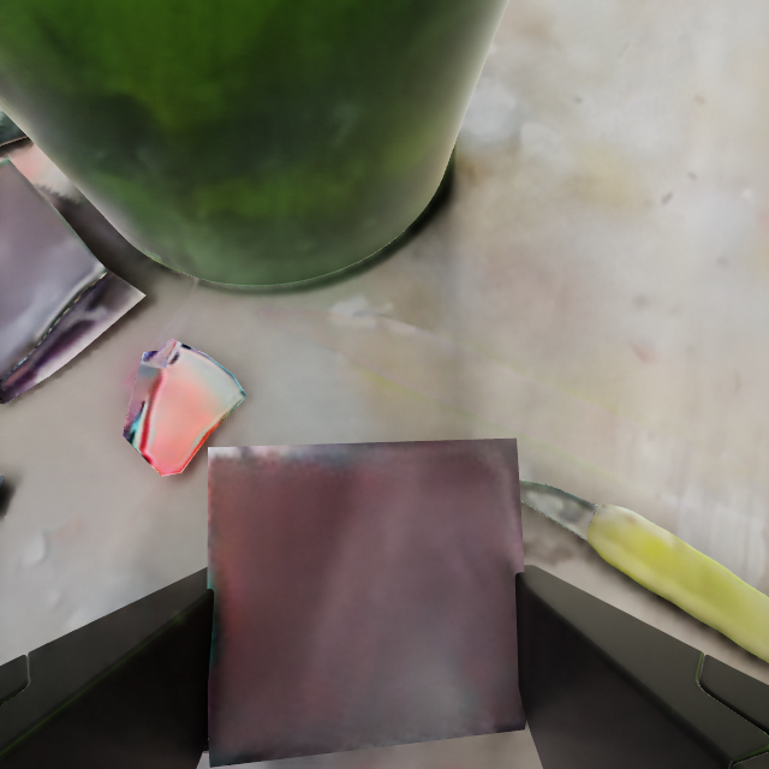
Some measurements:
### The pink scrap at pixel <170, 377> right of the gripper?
No.

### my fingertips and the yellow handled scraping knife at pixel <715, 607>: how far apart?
9.0 centimeters.

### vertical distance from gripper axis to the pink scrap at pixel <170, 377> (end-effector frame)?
Up 2.6 centimeters.

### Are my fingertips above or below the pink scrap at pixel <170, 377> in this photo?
Below.

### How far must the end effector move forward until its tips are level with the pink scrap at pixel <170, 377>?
6.7 centimeters.

